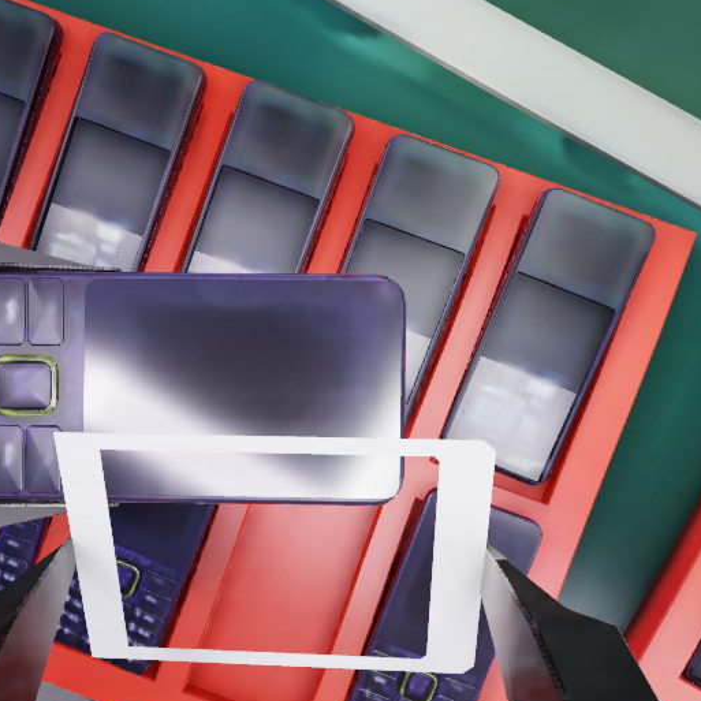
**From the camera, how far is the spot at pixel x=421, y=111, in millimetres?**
406 mm

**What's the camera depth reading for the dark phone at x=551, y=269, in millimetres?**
363 mm

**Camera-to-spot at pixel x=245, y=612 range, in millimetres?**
366 mm

